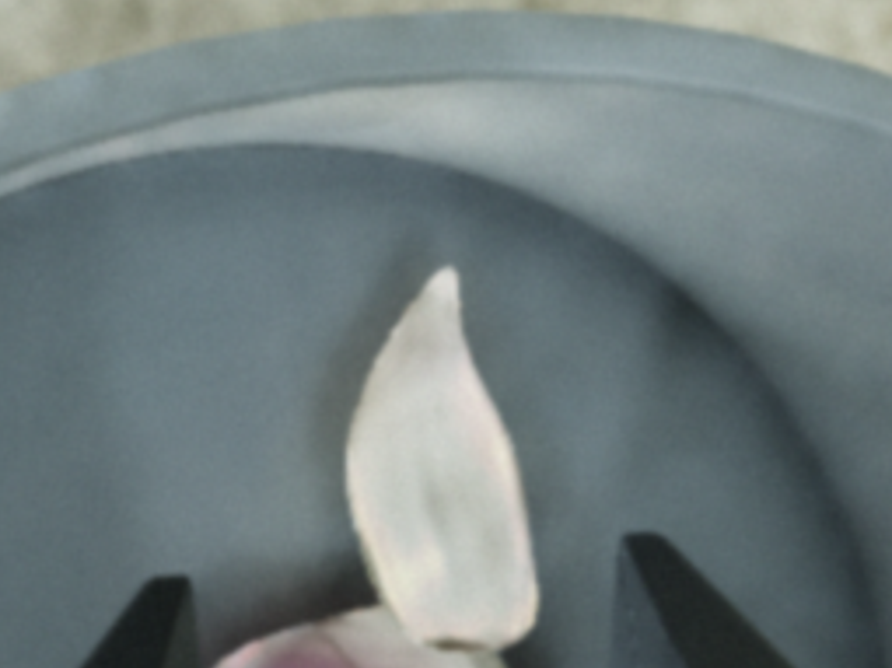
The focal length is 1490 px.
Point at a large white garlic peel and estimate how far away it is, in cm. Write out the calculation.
Pixel: (407, 428)
Edge pixels: (400, 318), (467, 653)
Size in the image = sqrt((467 - 400)^2 + (653 - 318)^2) = 342 px
Real size ≈ 3.6 cm
Distance from the camera = focal length * real size / size in the image = 1490 * 3.6 / 342 = 15.7 cm
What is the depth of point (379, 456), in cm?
16.3
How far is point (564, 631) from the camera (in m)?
0.175
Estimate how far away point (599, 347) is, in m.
0.175
